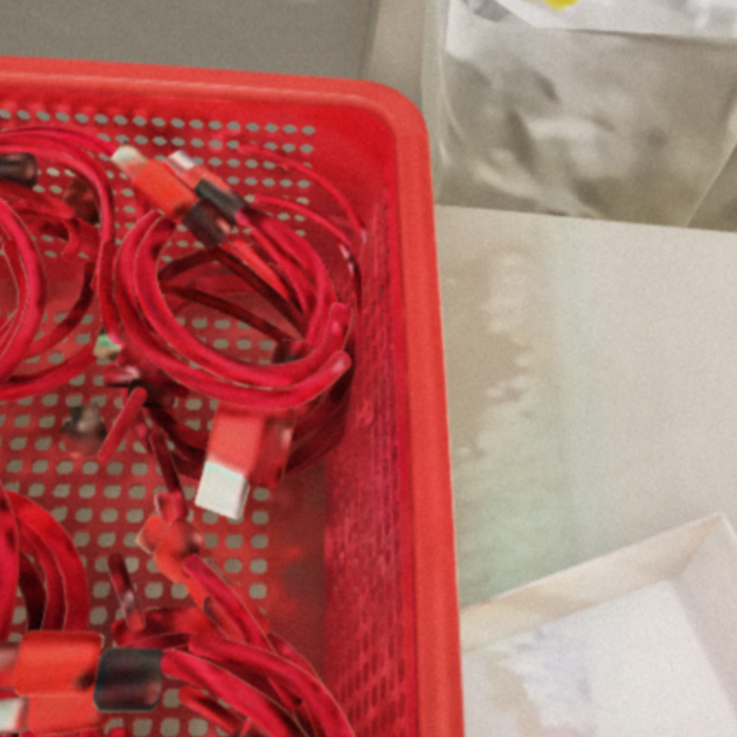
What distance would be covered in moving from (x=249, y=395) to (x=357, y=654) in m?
0.067

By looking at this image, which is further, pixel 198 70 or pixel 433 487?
pixel 198 70

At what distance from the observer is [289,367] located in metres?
0.262

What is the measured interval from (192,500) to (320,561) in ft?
0.126

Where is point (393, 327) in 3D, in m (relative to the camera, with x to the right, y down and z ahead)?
(0.006, -0.010, 0.275)

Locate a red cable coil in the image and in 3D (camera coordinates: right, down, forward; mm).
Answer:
(151, 177), at (-52, -46, 274)

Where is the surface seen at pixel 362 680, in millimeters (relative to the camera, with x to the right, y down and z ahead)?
(-1, 70, 266)

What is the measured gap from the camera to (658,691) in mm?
305

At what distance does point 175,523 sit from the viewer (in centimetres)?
24.9

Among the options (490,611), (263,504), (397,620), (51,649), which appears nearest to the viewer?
(51,649)

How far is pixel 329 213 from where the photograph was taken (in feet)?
1.076

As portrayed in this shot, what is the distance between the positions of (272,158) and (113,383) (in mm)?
75

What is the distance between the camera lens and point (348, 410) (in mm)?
309

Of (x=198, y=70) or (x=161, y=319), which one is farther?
(x=198, y=70)

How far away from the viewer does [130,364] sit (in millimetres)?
280

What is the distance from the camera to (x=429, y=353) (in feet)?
0.860

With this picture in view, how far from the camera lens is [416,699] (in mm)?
227

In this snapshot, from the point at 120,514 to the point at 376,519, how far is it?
0.080 m
